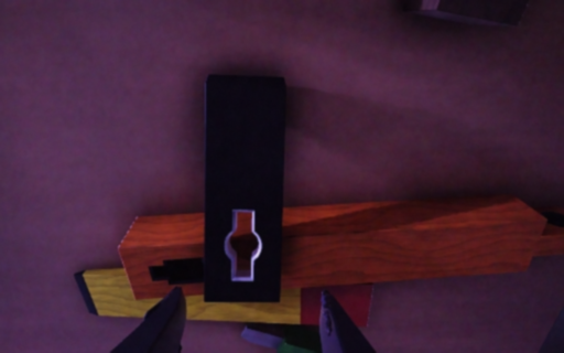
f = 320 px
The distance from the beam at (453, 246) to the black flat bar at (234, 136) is 9 cm.
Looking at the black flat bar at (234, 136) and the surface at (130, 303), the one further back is the surface at (130, 303).
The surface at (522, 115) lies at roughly 12 cm from the camera.
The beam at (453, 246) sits 12 cm from the camera.
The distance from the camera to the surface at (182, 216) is 13 cm.
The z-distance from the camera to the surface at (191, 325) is 16 cm.
